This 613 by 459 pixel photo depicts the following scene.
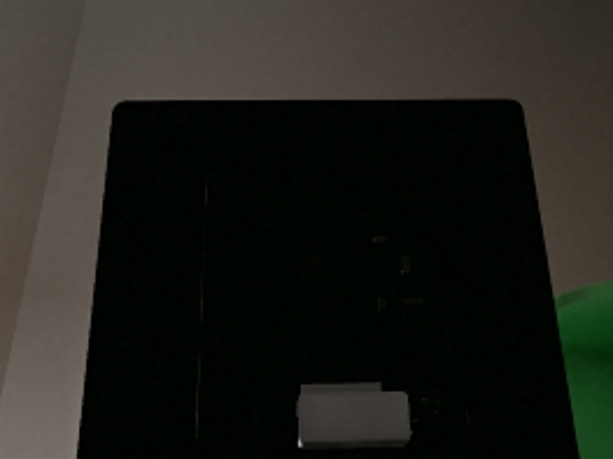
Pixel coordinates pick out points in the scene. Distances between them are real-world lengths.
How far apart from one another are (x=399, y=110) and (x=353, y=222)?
1.5 centimetres

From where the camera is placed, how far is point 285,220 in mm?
91

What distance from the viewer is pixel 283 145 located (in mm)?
94

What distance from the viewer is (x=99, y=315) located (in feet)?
0.277

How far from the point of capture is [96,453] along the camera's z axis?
0.078m

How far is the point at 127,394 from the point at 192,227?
1.9 cm

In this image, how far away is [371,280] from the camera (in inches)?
3.50

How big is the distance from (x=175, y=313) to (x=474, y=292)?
31 millimetres

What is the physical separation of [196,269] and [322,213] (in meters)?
0.015

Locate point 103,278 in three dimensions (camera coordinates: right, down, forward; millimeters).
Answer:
(-21, 5, 86)

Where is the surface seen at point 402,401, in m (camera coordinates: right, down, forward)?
(0.009, 0.016, 0.078)

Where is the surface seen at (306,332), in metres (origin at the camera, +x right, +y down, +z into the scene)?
(0.000, 0.011, 0.086)

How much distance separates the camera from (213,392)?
0.273 ft

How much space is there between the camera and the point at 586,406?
7.36 inches

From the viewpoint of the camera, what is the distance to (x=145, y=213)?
0.295 feet

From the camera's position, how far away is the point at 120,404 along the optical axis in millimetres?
80

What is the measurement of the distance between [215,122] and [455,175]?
0.028m
